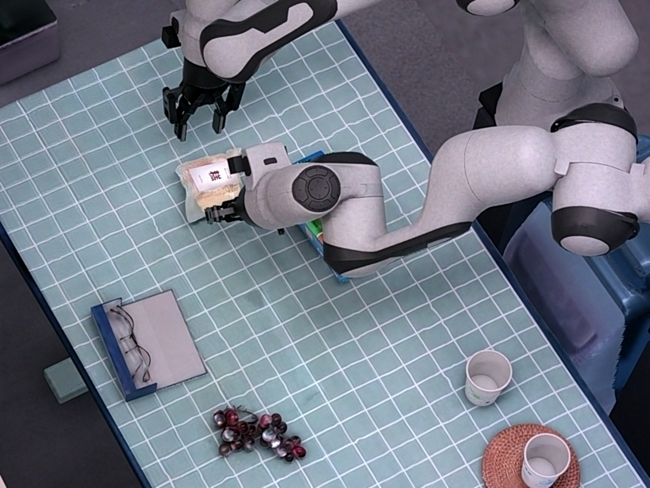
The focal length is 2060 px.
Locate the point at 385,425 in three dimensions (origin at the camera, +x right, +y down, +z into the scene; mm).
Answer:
(94, 284, 3227)

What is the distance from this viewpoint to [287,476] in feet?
10.412

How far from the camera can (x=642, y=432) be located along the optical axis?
11.536 ft

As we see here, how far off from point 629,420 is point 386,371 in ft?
1.681

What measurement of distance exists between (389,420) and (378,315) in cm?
18.2

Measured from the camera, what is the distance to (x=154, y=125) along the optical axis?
344.3 cm

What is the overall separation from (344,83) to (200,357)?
1.876ft

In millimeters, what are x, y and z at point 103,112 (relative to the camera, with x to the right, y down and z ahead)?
(-370, -219, 3446)

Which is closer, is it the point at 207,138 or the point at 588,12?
the point at 588,12

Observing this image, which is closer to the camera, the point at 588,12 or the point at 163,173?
the point at 588,12

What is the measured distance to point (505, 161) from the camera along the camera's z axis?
2.826 m

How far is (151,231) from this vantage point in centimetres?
335.0

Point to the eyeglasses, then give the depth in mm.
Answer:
(131, 327), 3243 mm

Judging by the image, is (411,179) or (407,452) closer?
(407,452)

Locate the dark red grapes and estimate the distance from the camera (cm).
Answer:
(269, 440), 315.0 cm

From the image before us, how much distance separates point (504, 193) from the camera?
2852mm

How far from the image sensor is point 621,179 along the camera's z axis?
283.0cm

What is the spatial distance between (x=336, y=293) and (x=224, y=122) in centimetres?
33.1

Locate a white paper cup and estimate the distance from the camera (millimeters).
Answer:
(489,363), 3243 millimeters

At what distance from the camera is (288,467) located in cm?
318.0
